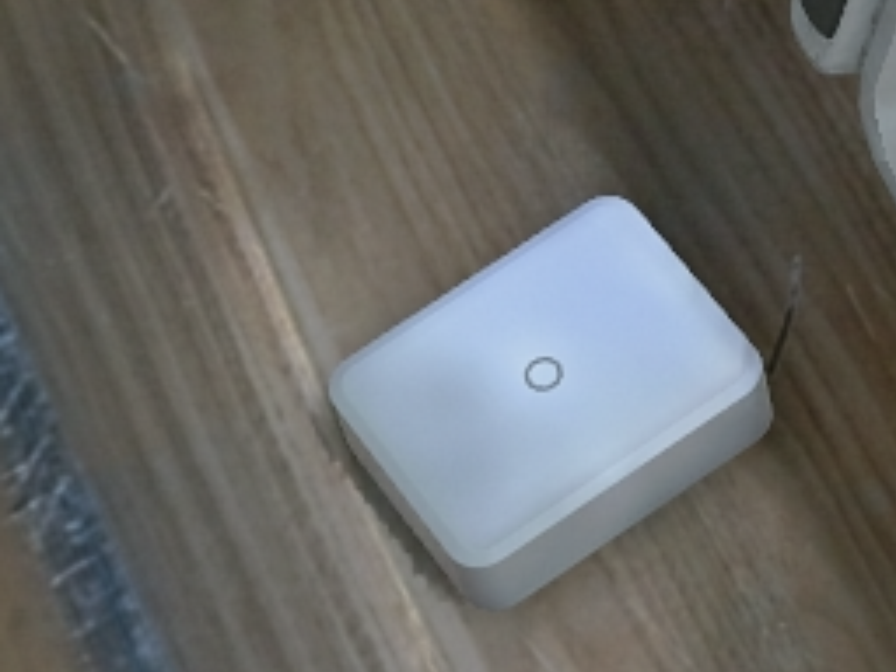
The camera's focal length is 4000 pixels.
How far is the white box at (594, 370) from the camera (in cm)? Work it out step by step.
Real size ≈ 10.1 cm
Endpoints: (395, 506), (708, 294)
Size in pixels = √((708 − 395)² + (506 − 294)²) = 378 px
Depth = focal length × real size ÷ size in pixels = 4000 × 10.1 ÷ 378 = 106.9 cm
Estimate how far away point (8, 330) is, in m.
1.12
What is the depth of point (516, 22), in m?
1.16
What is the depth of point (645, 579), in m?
1.06
